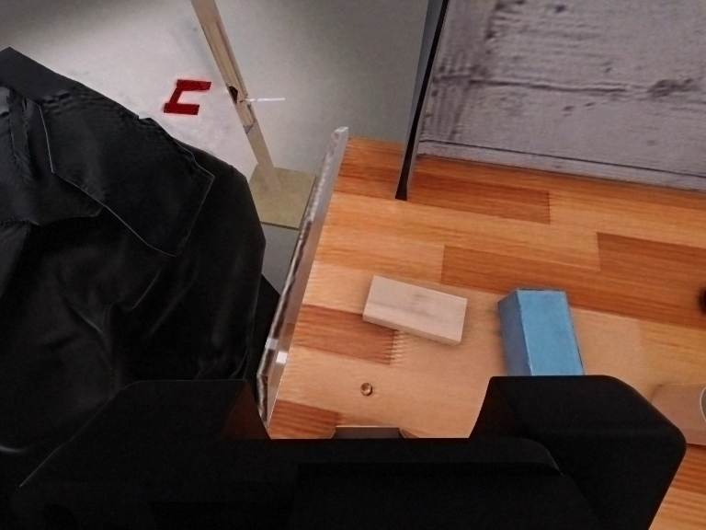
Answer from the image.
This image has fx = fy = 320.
Depth-wise, of the long flat wooden block @ (x=426, y=310) and pixel (x=470, y=211), the nearer is the long flat wooden block @ (x=426, y=310).
From the look of it, pixel (x=455, y=369) is 195 millimeters from the camera.
Pixel (x=303, y=463) is at a depth of 34 millimeters.
The distance from the camera to pixel (x=175, y=217) comes out to 231 millimeters.
For pixel (x=86, y=233) versus pixel (x=5, y=434), closer to the camera is pixel (x=5, y=434).
The distance separating pixel (x=470, y=211) and the long flat wooden block @ (x=426, y=310) is roughly 91 millimeters.
